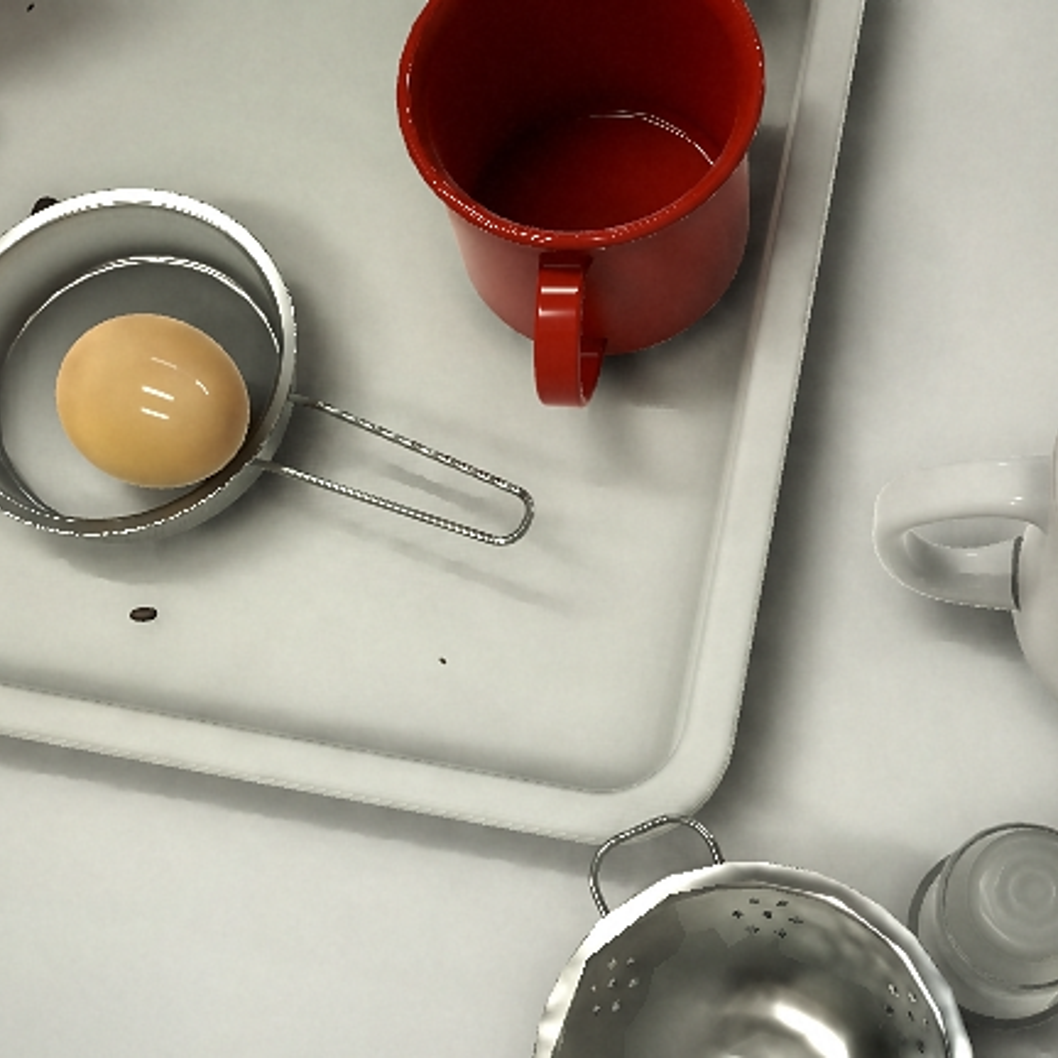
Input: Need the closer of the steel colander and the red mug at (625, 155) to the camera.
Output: The steel colander
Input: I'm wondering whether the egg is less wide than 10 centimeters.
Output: Yes
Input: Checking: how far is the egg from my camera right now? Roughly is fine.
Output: 52 centimeters
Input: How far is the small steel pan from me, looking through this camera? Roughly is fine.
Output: 58 centimeters
